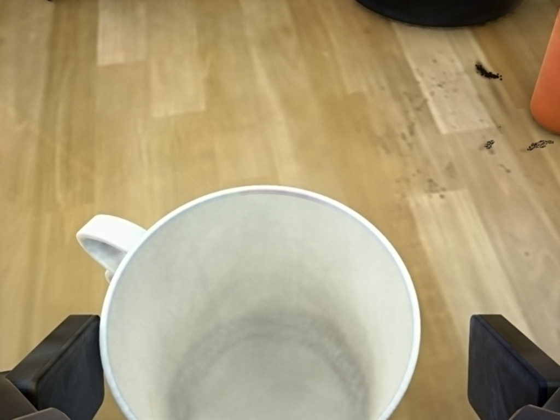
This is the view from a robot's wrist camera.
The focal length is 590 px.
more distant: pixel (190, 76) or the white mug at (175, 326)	pixel (190, 76)
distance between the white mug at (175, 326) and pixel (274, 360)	40 mm
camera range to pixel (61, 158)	274 mm
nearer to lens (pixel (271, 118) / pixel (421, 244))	pixel (421, 244)
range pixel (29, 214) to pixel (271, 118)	118 mm
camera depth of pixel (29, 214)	255 mm
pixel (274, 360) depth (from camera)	200 mm
